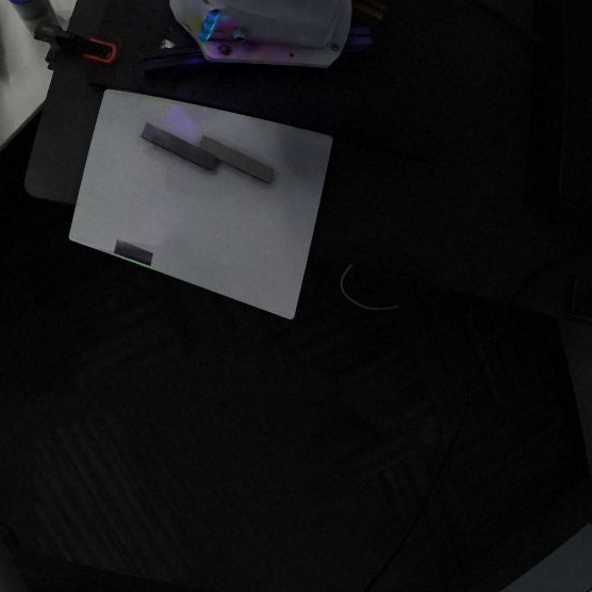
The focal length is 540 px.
The vector from the board @ 155,179 to the point at 56,276 has a length of 0.9 metres.
A string stretched from the point at 203,457 to the point at 300,532 would measure 0.4 metres.
Between the point at 56,276 and the board @ 155,179, the more distant from the lens is the point at 56,276.
The z-distance from the camera to the point at 121,393 is 1.5 metres.
Relative to the camera, the point at 203,457 sits at a depth of 1.5 metres.
The point at 434,439 sits 1.7 metres from the camera.
The point at 300,532 is at a depth of 1.6 metres.
